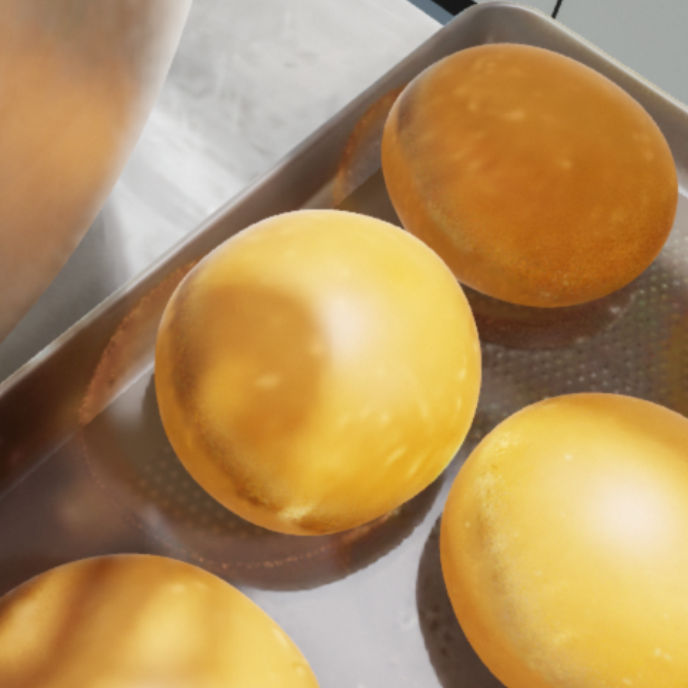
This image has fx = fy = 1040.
> Are the camera and the unscored orange bun located at (460, 175) separated by more than 20 inches?
No
> Of point (680, 530) and point (151, 388), which lies nearer to the camera?
Point (680, 530)
> Point (687, 556) and point (429, 123): which one is nearer to the camera?
Point (687, 556)
> Compare point (47, 279) with point (296, 245): which one is closer to the camera?
Point (47, 279)
> Can you tell how far point (570, 475) is from the camera?
10.8 inches
